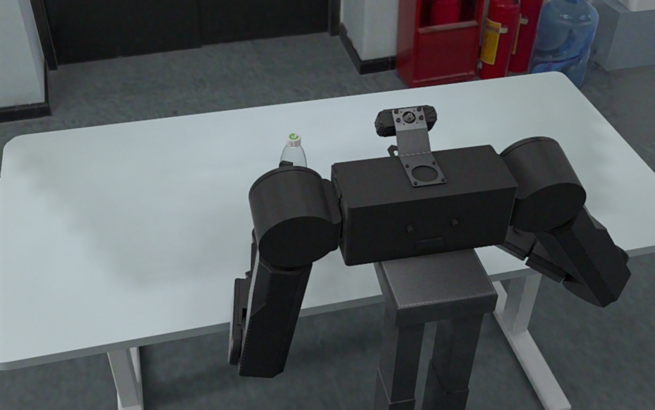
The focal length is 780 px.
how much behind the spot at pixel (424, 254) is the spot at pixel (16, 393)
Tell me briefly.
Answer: About 3.6 ft.
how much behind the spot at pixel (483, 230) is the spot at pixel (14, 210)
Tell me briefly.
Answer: About 2.1 ft.
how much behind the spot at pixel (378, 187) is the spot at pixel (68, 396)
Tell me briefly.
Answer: About 3.7 ft.
